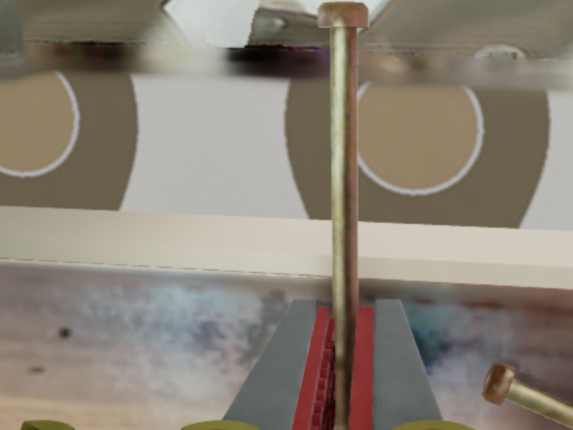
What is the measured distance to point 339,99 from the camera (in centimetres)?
14.3

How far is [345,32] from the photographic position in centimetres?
14.1

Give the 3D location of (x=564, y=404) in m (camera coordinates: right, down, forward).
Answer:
(0.056, 0.038, 0.170)

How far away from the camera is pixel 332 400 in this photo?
142mm

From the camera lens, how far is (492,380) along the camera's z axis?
6.67 inches

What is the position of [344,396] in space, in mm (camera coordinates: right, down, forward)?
(11, 32, 153)

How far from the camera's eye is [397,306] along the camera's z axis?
14.8 centimetres

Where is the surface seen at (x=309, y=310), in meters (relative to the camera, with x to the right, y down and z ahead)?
(0.004, 0.016, 0.147)

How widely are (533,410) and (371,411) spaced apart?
2.92 inches

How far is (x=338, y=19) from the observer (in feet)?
0.456

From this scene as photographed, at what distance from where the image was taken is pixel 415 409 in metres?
0.107

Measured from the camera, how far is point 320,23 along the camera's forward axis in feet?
0.465

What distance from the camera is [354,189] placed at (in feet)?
0.481
